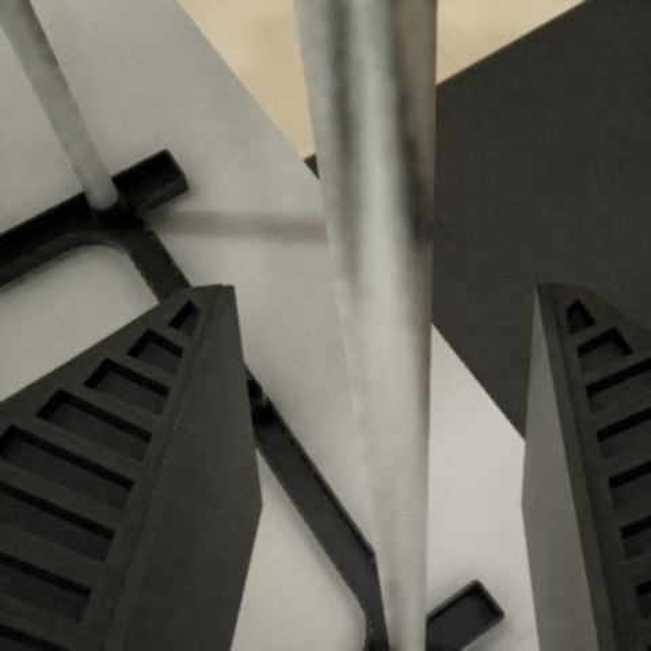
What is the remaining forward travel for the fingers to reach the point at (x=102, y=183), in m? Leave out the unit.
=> 0.205
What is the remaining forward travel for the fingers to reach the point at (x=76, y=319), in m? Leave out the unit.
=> 0.186
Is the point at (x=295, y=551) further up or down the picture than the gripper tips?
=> down
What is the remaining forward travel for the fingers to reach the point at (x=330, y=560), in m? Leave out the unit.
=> 0.120
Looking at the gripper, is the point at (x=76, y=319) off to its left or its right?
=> left
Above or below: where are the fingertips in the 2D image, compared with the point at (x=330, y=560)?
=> above
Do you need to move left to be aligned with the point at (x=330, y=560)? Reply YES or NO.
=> YES
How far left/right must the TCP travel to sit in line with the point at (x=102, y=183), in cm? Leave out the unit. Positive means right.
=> -9.6
